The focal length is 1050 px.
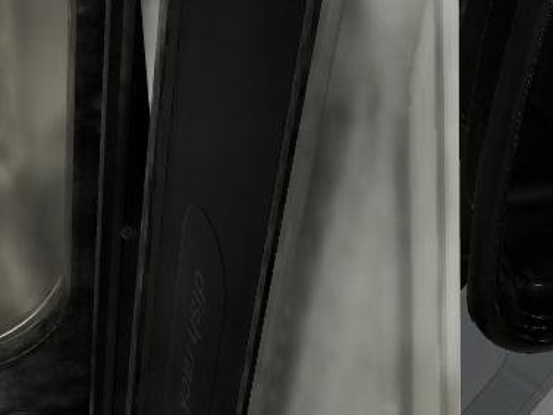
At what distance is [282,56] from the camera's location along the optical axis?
0.24 metres

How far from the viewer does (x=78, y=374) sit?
1.615ft

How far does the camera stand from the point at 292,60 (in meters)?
0.24

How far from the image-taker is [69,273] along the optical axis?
0.46m

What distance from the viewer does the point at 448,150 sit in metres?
0.19

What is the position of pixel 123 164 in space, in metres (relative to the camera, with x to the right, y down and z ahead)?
(-0.058, -0.016, 0.402)

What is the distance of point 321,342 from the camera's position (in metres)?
0.28

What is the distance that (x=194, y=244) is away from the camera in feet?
1.05

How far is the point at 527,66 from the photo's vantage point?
0.792 feet

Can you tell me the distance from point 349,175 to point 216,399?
0.323ft

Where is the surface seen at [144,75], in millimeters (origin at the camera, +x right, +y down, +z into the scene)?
(-49, -49, 393)

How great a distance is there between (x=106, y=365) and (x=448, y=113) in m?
0.27

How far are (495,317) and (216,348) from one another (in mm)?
84

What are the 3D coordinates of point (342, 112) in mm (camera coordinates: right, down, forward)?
(16, -23, 257)

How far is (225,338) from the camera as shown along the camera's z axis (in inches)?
12.04
